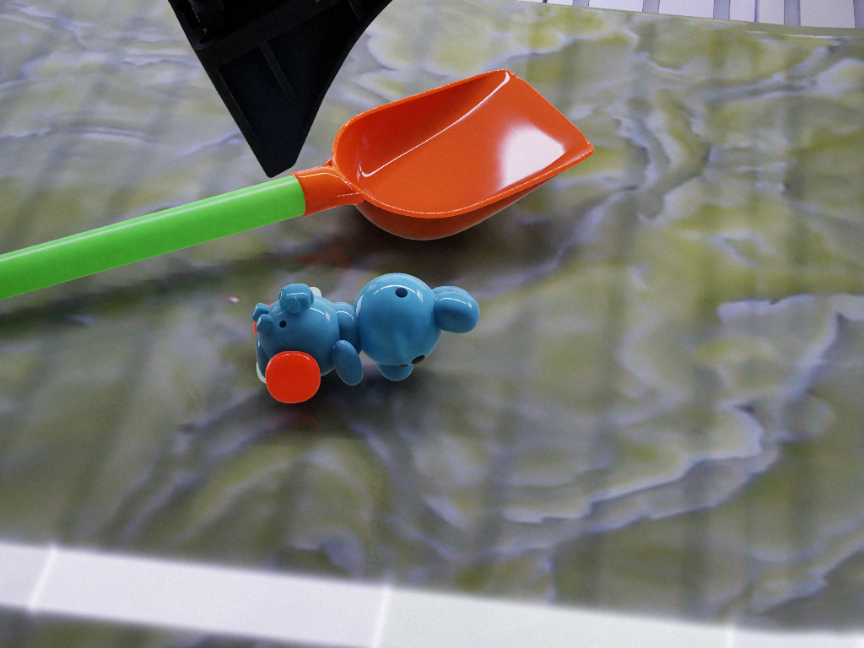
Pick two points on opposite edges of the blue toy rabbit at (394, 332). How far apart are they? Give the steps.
Real span ≈ 9.2 cm
Endpoints: (255, 347), (476, 324)
Span in the image = √((476 - 255)² + (347 - 324)²) = 222 px
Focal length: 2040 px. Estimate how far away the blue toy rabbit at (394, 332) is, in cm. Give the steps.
Distance = focal length · real span / span in the image = 2040 · 9.2 / 222 = 84.5 cm
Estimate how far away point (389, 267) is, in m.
0.936
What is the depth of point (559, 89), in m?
1.077
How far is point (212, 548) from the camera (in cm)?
77.7
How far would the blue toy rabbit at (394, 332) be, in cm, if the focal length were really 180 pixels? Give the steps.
Distance = focal length · real span / span in the image = 180 · 9.2 / 222 = 7.5 cm
